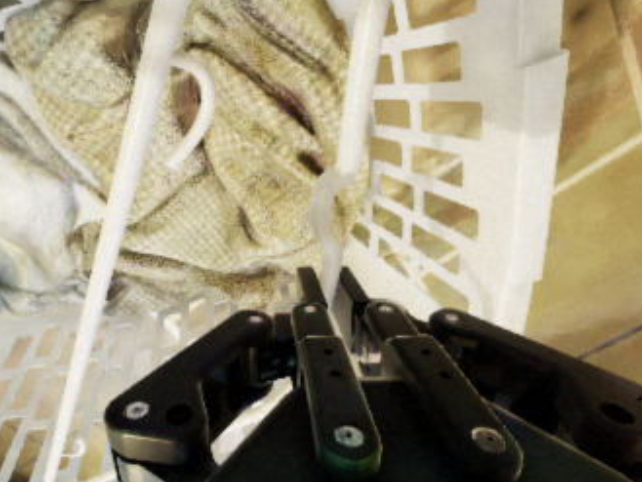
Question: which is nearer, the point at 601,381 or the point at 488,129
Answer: Between the point at 601,381 and the point at 488,129, the one more in the foreground is the point at 601,381.

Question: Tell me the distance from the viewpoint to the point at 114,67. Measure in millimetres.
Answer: The photo places the point at 114,67 at a depth of 274 millimetres.

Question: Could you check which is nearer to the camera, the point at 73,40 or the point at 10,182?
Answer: Of the point at 73,40 and the point at 10,182, the shallower in depth is the point at 73,40.

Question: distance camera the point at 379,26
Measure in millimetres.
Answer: The point at 379,26 sits 101 millimetres from the camera.

